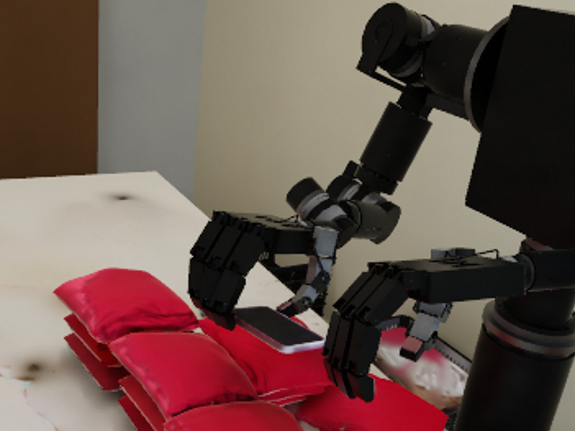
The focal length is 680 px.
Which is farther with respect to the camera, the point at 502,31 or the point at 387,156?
the point at 387,156

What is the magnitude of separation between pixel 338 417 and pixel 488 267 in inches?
19.61

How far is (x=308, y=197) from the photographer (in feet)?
4.114

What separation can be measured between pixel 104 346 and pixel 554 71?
85.1 centimetres

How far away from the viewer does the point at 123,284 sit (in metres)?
1.218

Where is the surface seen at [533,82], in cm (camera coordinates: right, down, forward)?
(38.4, -20.6, 107.1)

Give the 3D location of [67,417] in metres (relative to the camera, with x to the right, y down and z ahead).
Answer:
(-0.362, 0.334, 1.118)

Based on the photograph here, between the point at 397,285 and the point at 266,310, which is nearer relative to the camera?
the point at 397,285

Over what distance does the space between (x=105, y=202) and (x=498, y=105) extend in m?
1.272

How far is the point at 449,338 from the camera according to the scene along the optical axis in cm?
250.5

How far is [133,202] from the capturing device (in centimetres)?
206.1

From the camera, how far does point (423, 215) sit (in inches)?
101.39

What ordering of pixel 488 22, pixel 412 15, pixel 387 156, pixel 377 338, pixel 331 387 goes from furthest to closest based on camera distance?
pixel 488 22, pixel 387 156, pixel 412 15, pixel 331 387, pixel 377 338

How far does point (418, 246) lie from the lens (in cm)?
261.2

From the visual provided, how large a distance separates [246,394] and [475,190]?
1.722 ft

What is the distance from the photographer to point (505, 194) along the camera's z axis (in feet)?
3.715

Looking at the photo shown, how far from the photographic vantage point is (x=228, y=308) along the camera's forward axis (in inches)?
36.52

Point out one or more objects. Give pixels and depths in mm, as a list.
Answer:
- black phone [274,323]: 953 mm
- red garment [375,425]: 1150 mm
